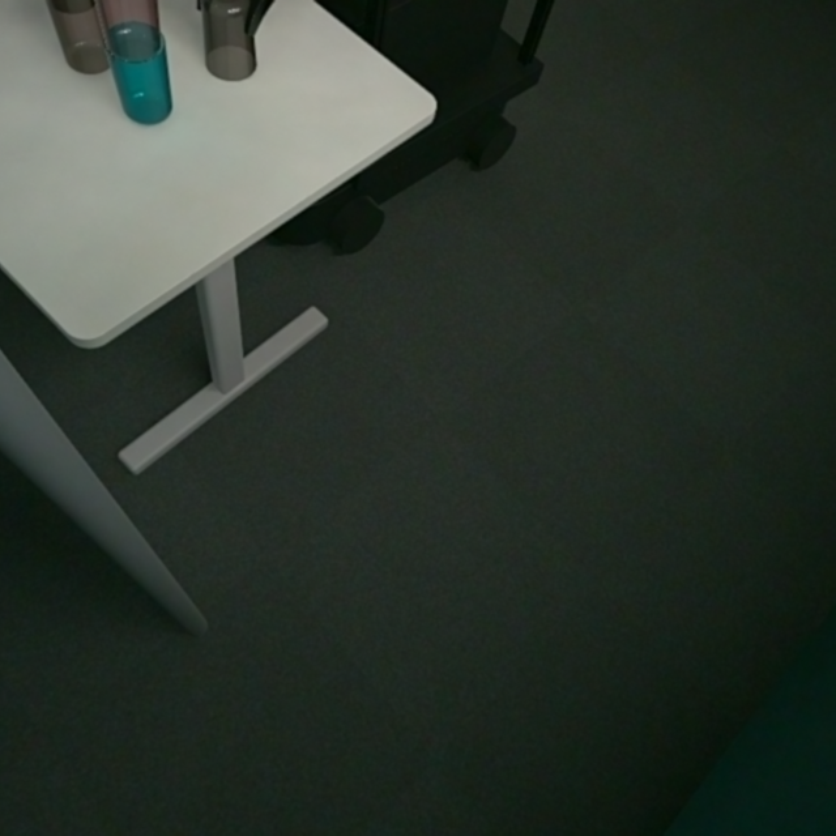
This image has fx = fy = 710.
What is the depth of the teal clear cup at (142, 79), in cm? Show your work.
Physical span ≈ 6.4 cm
Opposite edges: (115, 83), (169, 76)
Apparent span = √((169 − 115)² + (83 − 76)²) = 54 px
Distance from the camera = focal length × physical span / apparent span = 710 × 6.4 / 54 = 84.1 cm
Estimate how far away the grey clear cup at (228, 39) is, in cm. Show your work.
Physical span ≈ 6.6 cm
Opposite edges: (203, 41), (254, 38)
Apparent span = √((254 − 203)² + (41 − 38)²) = 51 px
Distance from the camera = focal length × physical span / apparent span = 710 × 6.6 / 51 = 91.9 cm
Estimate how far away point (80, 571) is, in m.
1.386
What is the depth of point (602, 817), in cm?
133.1
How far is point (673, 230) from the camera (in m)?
1.985
